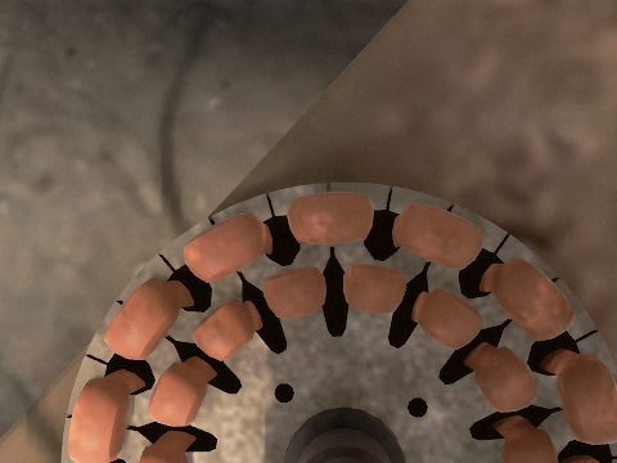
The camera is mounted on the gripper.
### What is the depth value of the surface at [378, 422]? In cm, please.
13.8

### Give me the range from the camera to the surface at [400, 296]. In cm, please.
14.1

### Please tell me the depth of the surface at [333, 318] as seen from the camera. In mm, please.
158

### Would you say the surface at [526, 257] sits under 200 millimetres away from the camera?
yep

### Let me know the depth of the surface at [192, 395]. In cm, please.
14.0

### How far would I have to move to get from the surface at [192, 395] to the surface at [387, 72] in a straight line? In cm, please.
8.8

